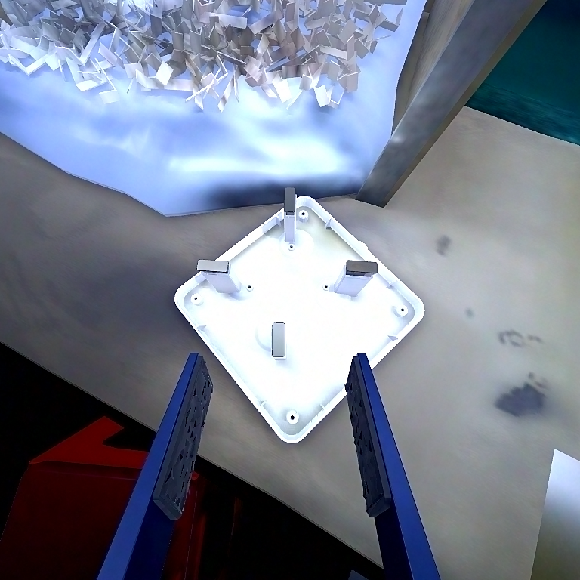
- Can you tell how far point [288, 411] is from the camera?
[A] 188 mm
[B] 290 mm
- A
- Which object, point [80, 435] or point [285, 364], has more distance to the camera?
[A] point [285, 364]
[B] point [80, 435]
- B
- From the camera, how far is point [144, 49]?
[A] 145 mm
[B] 230 mm
- B
- What's the z-distance of point [11, 81] from the camera?
[A] 248 mm
[B] 779 mm
[C] 440 mm
[D] 140 mm
- A
- Which object, point [457, 55] or point [81, 459], has more distance to the camera?
[A] point [81, 459]
[B] point [457, 55]
- A
- If you measured straight from point [80, 435] to point [288, 411] with a ruler, what would you get?
[A] 309 mm
[B] 621 mm
[C] 438 mm
[D] 881 mm
- B
